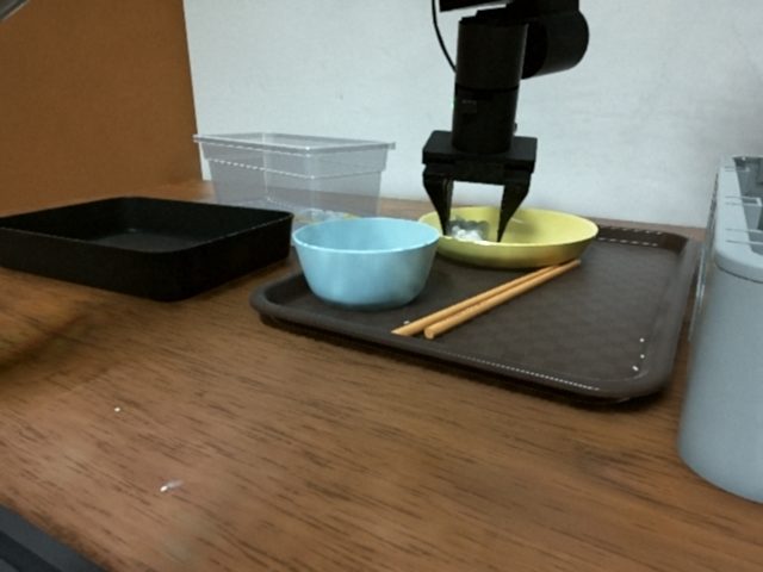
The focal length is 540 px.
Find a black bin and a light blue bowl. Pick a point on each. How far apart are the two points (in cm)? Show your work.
Black bin: pixel (223, 246), depth: about 47.8 cm
Light blue bowl: pixel (394, 272), depth: about 40.4 cm
Offset across the image: about 15.0 cm
Depth offset = 47.8 - 40.4 = 7.4 cm
Total distance = sqrt(offset across the image^2 + depth offset^2) = sqrt(15.0^2 + 7.4^2) = 16.7 cm
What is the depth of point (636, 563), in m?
0.198
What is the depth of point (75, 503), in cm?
22.9
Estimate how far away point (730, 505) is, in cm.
22.6
